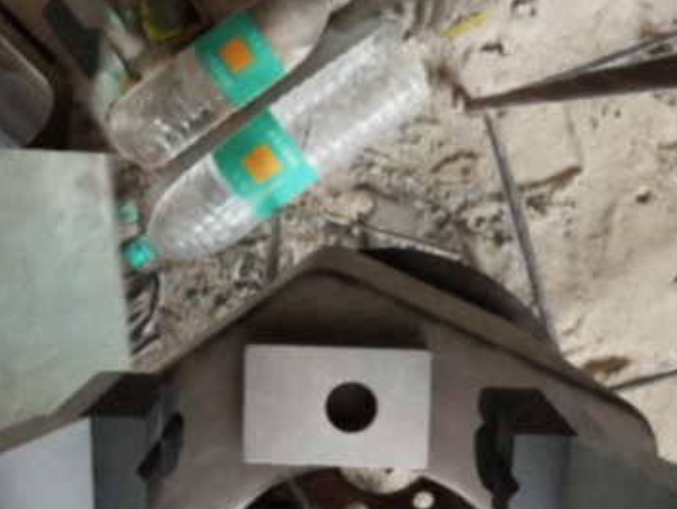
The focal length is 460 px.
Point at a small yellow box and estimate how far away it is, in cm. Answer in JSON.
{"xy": [165, 22], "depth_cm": 41.9}
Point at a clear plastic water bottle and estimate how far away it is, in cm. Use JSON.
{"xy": [205, 198], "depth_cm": 37.9}
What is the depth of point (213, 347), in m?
0.098
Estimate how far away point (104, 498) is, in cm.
7.1
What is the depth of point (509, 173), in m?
0.402
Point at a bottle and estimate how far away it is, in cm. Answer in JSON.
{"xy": [203, 67], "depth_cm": 37.7}
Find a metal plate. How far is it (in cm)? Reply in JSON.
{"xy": [287, 410], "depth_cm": 9.3}
